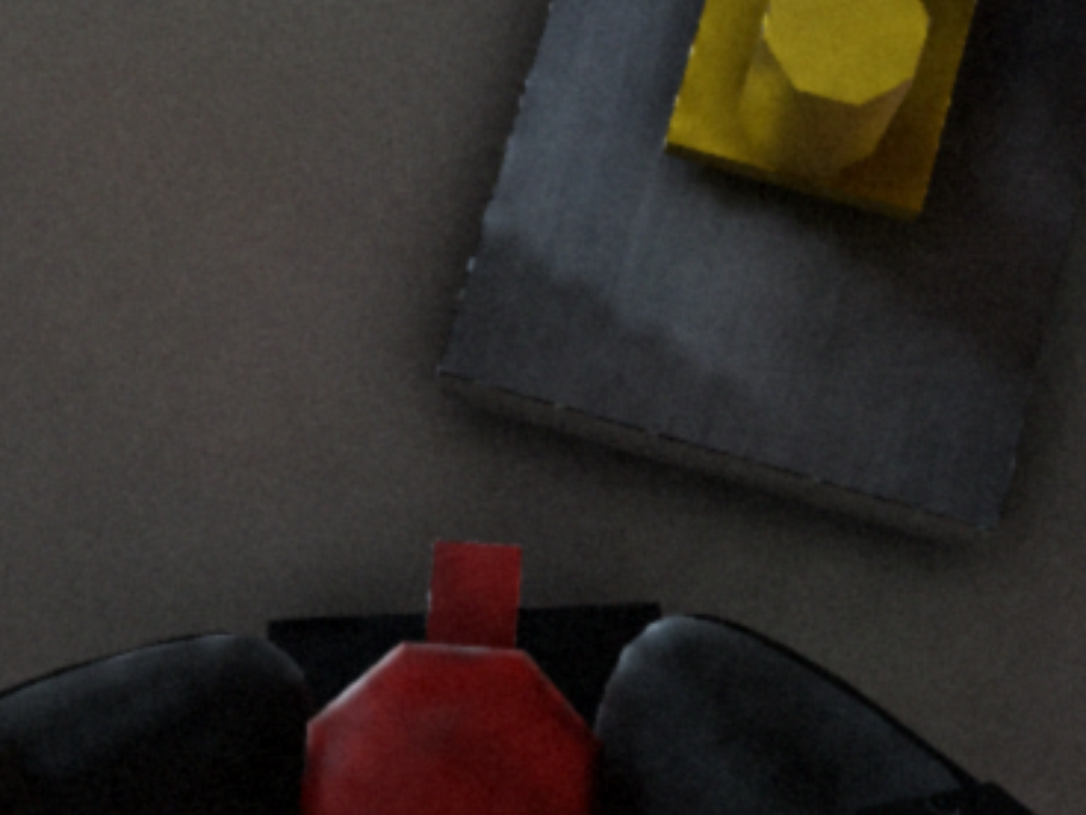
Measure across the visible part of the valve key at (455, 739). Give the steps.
Physical span: about 2.2 cm
Edge pixels: (307, 730), (604, 749)
Span in the image = sqrt((604 - 307)^2 + (749 - 730)^2) = 298 px
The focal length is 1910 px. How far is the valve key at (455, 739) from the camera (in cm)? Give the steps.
Distance = focal length * physical span / span in the image = 1910 * 2.2 / 298 = 14.1 cm
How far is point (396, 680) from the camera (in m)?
0.140
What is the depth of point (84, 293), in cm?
25.5
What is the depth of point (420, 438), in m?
0.251
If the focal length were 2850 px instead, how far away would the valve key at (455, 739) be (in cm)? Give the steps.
Distance = focal length * physical span / span in the image = 2850 * 2.2 / 298 = 21.0 cm
